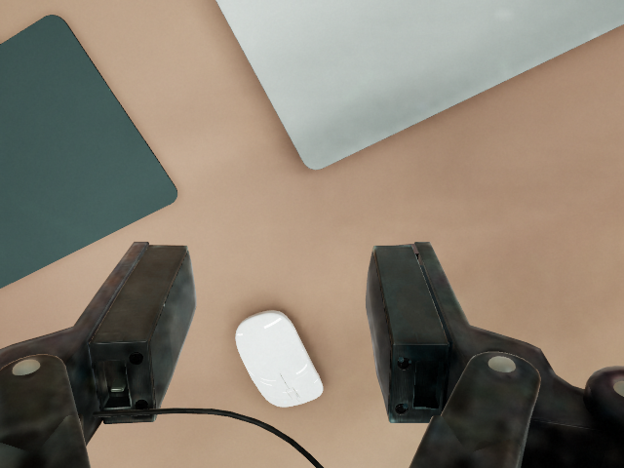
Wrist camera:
left or right for the spot at pixel (455,17)
Reply in plain English.
With the gripper as reference, the spot at pixel (455,17) sits to the right.

Camera view: the white mouse at (264,334) left or right of the gripper? Reply in plain English.
From the hand's current position, the white mouse at (264,334) is to the left.

How much does the wrist need to advance for the fingertips to be even with the white mouse at (264,334)? Reply in plain English.
In the gripper's forward direction, the gap from the tips to the white mouse at (264,334) measures 11.3 inches.

Relative to the hand, does the spot at pixel (217,372) fall on the left or right? Reply in plain English.
To reach the spot at pixel (217,372), the hand has to go left.

What would it take, sideways and vertically, for the arm to point at the spot at pixel (11,76)? Reply in plain English.
You point straight at the spot at pixel (11,76) after moving 8.6 inches left and 0.5 inches up.

Determine the vertical component, in the gripper camera image, of the white mouse at (264,334)'s offset from the gripper's pointing line. Reply in plain English.
Measured in the wrist cam image, the white mouse at (264,334)'s vertical distance from the end effector's aim line is 8.3 inches down.

